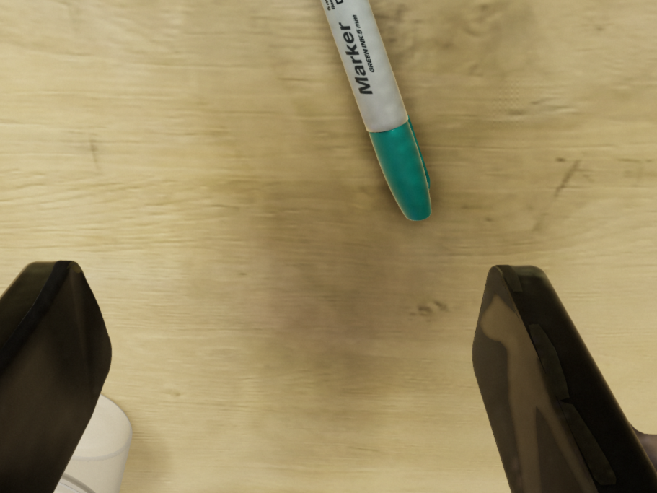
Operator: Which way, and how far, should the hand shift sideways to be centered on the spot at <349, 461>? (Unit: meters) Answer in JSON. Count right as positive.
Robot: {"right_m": 0.015}
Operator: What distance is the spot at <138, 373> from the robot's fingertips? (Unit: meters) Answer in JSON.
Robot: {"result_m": 0.292}
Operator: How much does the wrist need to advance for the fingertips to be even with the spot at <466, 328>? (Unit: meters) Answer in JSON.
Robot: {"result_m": 0.158}
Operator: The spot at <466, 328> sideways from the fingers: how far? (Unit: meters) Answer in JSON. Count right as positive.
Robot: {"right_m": 0.086}
